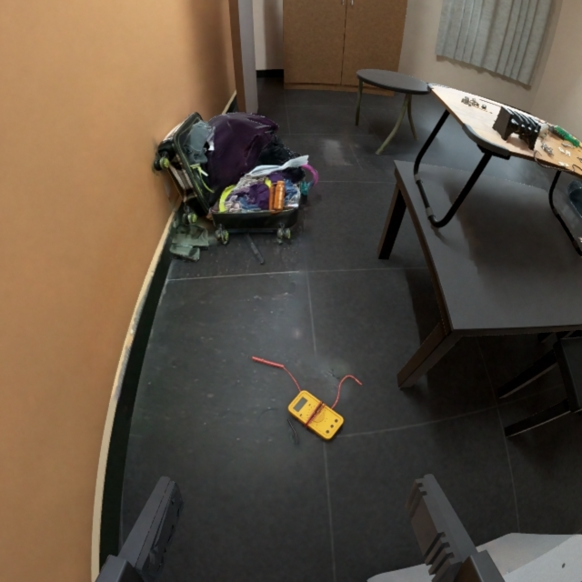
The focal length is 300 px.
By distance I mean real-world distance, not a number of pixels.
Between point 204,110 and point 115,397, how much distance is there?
1539mm

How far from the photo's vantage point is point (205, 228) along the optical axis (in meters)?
1.24

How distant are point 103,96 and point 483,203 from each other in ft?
3.71

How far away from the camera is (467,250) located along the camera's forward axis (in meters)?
0.64

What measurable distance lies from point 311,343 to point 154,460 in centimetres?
61.5

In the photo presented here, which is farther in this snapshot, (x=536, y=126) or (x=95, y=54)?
(x=95, y=54)

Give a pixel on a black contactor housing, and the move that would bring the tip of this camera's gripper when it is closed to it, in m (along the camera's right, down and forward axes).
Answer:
(517,122), offset (0.425, -0.390, 0.306)

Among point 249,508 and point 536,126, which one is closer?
point 536,126

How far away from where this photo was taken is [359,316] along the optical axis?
3.325 ft

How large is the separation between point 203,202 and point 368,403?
0.93 meters

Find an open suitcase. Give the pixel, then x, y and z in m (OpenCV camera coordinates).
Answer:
[240,211], at (-0.200, -0.315, 1.156)

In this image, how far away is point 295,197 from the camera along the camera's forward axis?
1.19 metres

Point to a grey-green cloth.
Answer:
(189, 248)

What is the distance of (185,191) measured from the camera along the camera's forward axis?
42.32 inches

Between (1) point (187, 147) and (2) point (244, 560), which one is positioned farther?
(1) point (187, 147)

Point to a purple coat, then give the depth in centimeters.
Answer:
(230, 153), 108.9 centimeters

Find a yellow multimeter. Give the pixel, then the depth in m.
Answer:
(306, 411), 0.801 m

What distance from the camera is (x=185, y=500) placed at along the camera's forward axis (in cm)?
66.1

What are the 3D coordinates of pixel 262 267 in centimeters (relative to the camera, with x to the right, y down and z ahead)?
(-10.9, -8.8, 114.1)

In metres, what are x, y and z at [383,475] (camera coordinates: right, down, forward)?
(0.258, 0.514, 0.708)

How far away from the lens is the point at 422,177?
813 millimetres

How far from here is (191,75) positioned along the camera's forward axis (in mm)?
1192
